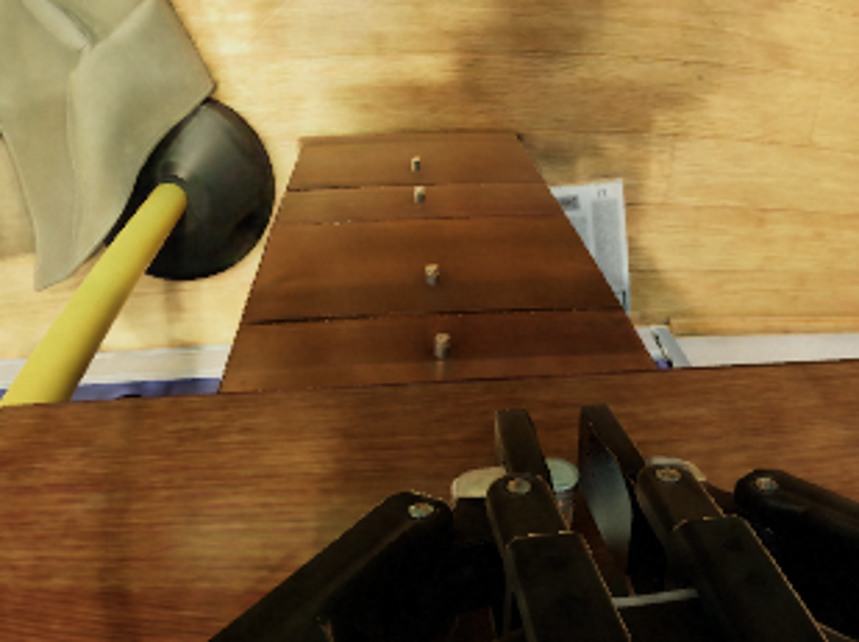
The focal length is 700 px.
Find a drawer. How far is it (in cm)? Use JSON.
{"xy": [396, 154], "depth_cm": 101.1}
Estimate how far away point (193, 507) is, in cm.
17.4
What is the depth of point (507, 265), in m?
0.694
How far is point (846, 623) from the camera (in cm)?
10.5
